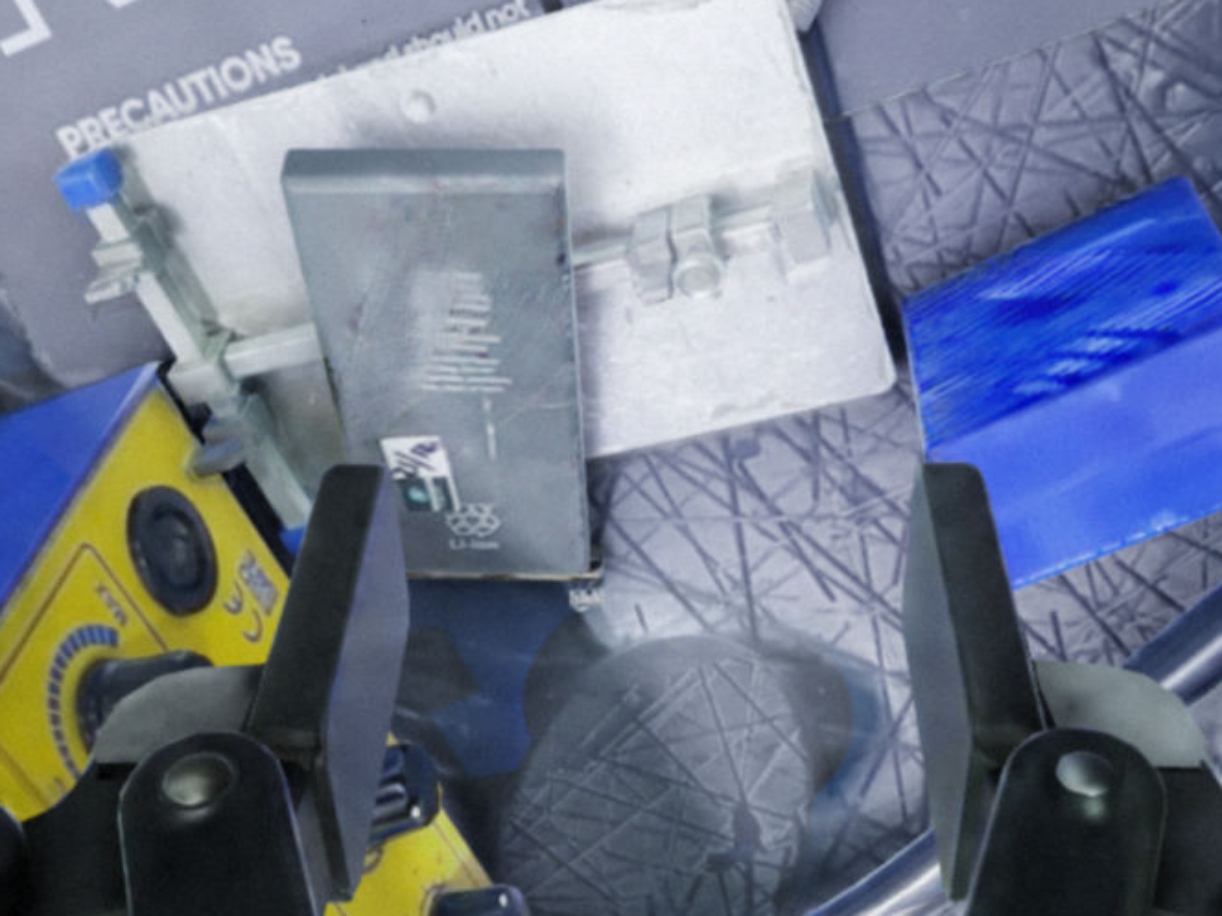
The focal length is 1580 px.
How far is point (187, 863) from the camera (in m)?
0.109
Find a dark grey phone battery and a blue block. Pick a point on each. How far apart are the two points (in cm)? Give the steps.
Dark grey phone battery: pixel (404, 330), depth ~ 25.0 cm
Blue block: pixel (1104, 349), depth ~ 22.5 cm
Offset in the image plane ~ 10.4 cm
Depth offset = 25.0 - 22.5 = 2.5 cm
Distance = sqrt(offset in the image plane**2 + depth offset**2) = sqrt(10.4**2 + 2.5**2) = 10.7 cm
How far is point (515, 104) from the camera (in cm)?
24.7
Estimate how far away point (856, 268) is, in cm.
26.2
